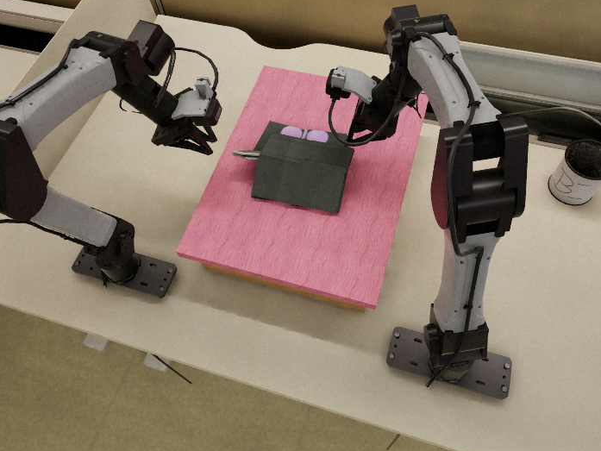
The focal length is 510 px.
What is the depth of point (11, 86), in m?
1.339
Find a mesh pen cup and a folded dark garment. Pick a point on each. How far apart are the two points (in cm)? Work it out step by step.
Mesh pen cup: pixel (576, 175), depth ≈ 95.0 cm
Folded dark garment: pixel (297, 153), depth ≈ 93.5 cm
Offset in the image plane ≈ 51.9 cm
Depth offset = 95.0 − 93.5 = 1.5 cm
Straight-line distance = √(offset in the image plane² + depth offset²) = √(51.9² + 1.5²) = 51.9 cm
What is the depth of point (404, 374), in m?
0.875
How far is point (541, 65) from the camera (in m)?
1.107
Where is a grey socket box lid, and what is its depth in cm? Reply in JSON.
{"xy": [589, 85], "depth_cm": 110.4}
